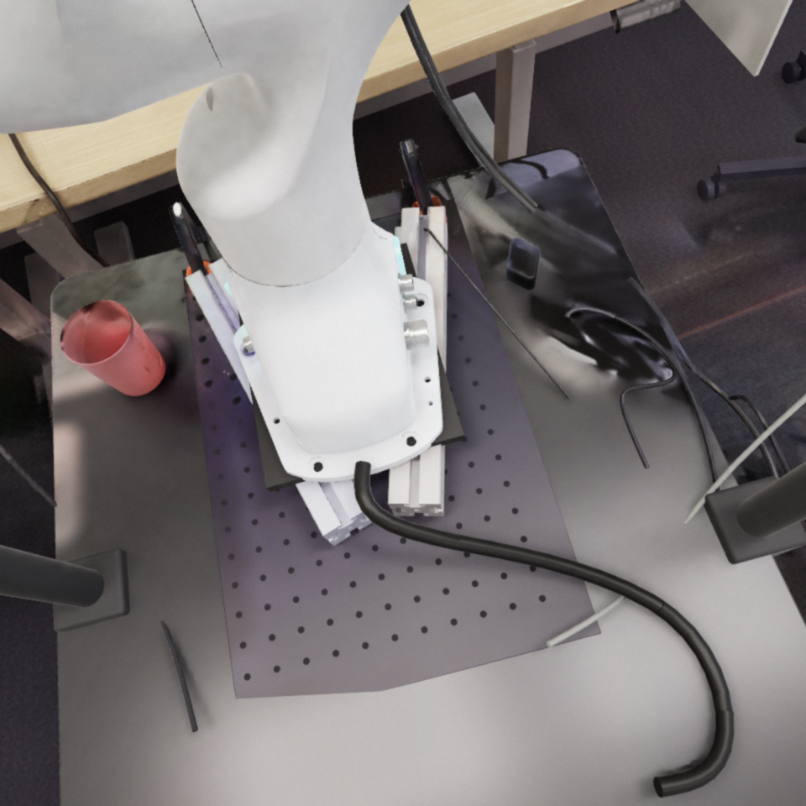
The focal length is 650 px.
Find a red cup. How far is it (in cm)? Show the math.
Location: (111, 346)
Edge pixels: (97, 377), (134, 318)
Size in the image = sqrt((134 - 97)**2 + (377 - 318)**2) = 70 px
Actual size ~ 6.7 cm
Distance from the camera = focal length * actual size / size in the image = 650 * 6.7 / 70 = 62.2 cm
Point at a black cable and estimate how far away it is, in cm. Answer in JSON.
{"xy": [39, 178], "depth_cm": 71.5}
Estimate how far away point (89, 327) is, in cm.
62.0
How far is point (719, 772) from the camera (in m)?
0.464
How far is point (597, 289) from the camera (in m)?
0.654
